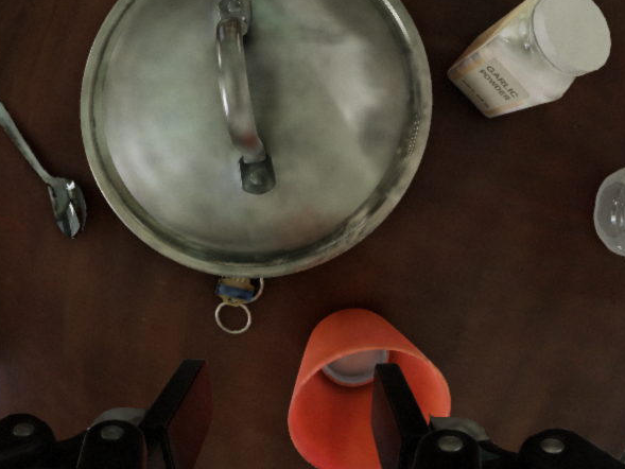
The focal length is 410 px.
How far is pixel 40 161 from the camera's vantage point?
0.23 metres

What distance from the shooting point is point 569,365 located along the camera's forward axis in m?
0.27

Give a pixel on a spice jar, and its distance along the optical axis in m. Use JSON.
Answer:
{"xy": [526, 62], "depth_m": 0.153}

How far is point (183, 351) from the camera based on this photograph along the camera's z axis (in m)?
0.26

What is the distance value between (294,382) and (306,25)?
0.714ft

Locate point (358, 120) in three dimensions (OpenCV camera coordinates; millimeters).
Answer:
(23, -57, 199)

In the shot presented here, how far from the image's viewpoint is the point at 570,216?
248mm

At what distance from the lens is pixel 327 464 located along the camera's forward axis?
0.18 metres

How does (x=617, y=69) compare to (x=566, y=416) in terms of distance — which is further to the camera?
(x=566, y=416)

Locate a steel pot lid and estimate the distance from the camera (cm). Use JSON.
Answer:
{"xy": [226, 136], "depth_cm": 19.5}

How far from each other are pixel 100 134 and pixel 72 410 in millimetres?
218

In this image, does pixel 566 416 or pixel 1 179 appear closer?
pixel 1 179

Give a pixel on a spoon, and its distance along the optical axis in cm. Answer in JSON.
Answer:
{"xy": [75, 214], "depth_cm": 23.1}

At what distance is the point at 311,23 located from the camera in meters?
0.19

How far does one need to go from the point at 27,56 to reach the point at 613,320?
19.41 inches

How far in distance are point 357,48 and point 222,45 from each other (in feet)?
0.25

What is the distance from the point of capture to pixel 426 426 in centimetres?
7.5

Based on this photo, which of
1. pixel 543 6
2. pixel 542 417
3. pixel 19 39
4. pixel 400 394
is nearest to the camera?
pixel 400 394

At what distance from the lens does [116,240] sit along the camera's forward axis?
0.800ft

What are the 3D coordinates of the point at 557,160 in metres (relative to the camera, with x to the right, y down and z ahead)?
(0.169, -0.048, 0.242)
